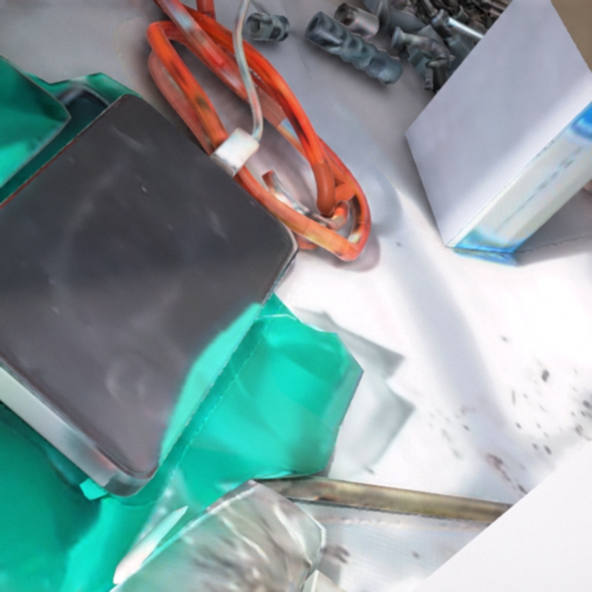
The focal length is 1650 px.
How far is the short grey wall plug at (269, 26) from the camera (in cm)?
65.2
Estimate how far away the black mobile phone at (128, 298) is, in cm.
44.8
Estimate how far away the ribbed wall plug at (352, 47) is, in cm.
66.9
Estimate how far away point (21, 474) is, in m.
0.397
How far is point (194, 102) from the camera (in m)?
0.557
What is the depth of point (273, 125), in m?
0.590
